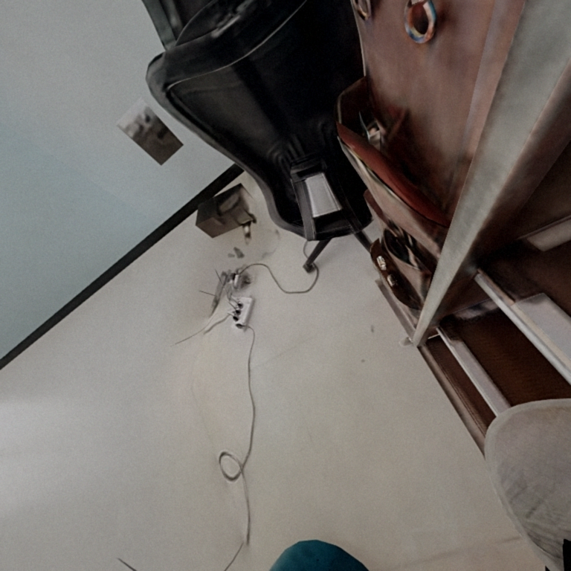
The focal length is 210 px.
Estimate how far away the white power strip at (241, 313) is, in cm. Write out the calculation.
True span ≈ 20.3 cm
Endpoints: (237, 328), (246, 298)
Span in the image = sqrt((246 - 237)^2 + (328 - 298)^2) = 31 px
Depth = focal length * true span / span in the image = 210 * 20.3 / 31 = 137.5 cm
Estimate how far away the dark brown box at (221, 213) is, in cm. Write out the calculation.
True span ≈ 51.3 cm
Endpoints: (197, 226), (253, 198)
Span in the image = sqrt((253 - 197)^2 + (226 - 198)^2) = 63 px
Depth = focal length * true span / span in the image = 210 * 51.3 / 63 = 171.0 cm
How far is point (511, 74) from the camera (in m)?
0.095
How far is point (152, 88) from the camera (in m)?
0.447
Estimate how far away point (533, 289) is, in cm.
21.0
